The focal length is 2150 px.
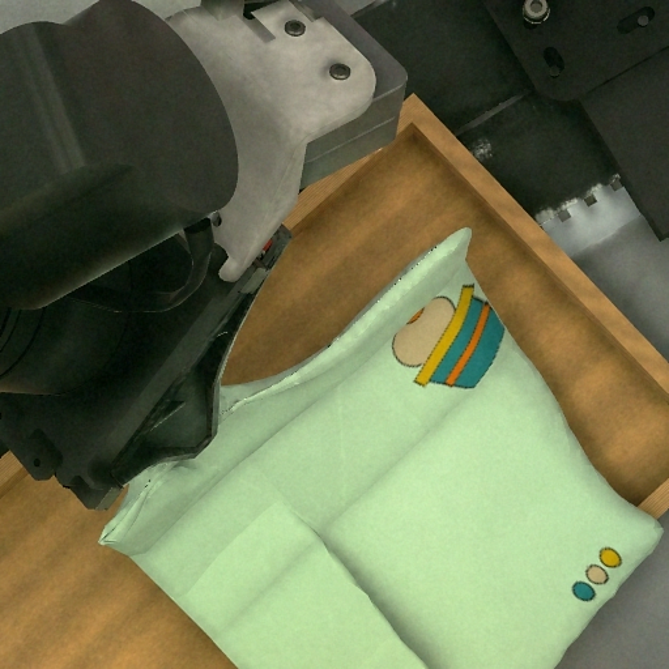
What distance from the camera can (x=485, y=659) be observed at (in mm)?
775

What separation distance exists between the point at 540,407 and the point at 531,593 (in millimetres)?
68

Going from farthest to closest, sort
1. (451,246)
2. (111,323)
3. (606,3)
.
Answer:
1. (606,3)
2. (451,246)
3. (111,323)

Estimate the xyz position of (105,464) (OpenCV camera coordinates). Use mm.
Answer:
(-66, 37, 618)

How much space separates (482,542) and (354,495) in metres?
0.05

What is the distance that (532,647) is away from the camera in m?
0.78

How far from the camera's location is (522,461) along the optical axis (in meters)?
0.79

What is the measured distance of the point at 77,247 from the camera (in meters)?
0.50

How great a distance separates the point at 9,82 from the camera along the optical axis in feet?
1.55

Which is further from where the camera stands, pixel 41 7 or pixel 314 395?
pixel 41 7

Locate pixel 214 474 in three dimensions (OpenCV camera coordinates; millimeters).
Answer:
(-42, 49, 753)

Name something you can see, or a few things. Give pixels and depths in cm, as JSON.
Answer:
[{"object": "wooden tray wall", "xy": [574, 286], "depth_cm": 80.3}]

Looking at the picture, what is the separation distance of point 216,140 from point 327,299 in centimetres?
30.9

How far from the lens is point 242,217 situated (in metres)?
0.59

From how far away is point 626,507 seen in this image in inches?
30.77

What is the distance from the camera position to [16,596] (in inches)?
32.01

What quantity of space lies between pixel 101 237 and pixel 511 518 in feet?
1.05

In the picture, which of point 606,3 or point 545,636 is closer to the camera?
point 545,636
